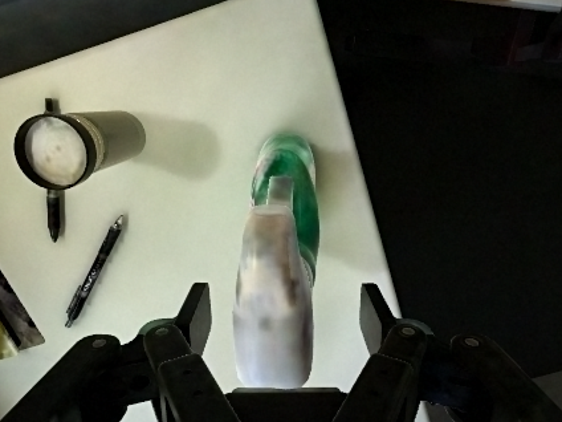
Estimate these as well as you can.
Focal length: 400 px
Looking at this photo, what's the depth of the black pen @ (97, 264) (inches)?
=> approximately 16.3 in
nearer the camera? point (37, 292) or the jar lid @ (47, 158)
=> the jar lid @ (47, 158)
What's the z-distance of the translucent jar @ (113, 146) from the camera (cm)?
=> approximately 31.5 cm
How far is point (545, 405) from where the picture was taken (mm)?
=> approximately 99 mm
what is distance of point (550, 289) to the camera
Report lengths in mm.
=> approximately 1459 mm
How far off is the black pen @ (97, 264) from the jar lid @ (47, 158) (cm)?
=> approximately 16.1 cm
